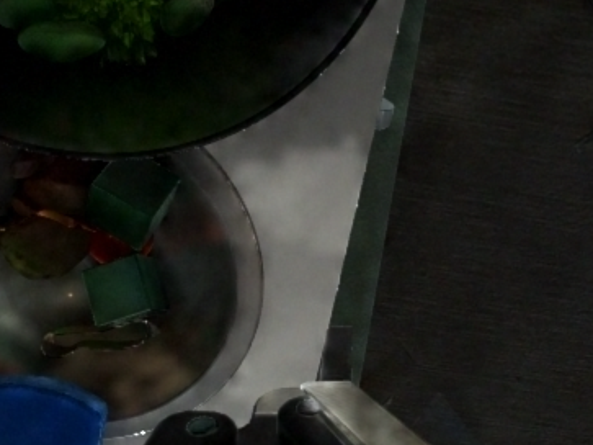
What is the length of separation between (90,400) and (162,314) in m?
0.065

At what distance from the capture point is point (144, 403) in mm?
323

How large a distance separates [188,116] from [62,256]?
15.6 centimetres

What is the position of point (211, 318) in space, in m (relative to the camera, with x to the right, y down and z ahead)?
(-0.042, 0.048, 0.337)

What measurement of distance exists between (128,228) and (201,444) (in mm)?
225

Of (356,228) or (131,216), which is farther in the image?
(356,228)

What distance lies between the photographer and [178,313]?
354 millimetres

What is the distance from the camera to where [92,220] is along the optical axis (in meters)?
0.326

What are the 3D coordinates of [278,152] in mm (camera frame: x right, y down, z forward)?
(-7, -28, 282)

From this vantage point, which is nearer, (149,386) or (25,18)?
(25,18)

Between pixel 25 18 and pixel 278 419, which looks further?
pixel 25 18

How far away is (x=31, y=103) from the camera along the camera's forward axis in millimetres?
213

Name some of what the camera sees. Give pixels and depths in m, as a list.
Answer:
- green cube (126, 295): 0.336 m
- dark green block (141, 208): 0.310 m

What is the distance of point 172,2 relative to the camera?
213mm

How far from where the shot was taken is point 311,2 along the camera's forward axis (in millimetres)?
218

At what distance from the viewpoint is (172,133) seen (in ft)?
0.664

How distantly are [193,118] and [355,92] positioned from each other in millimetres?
88

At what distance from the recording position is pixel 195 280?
1.154 feet
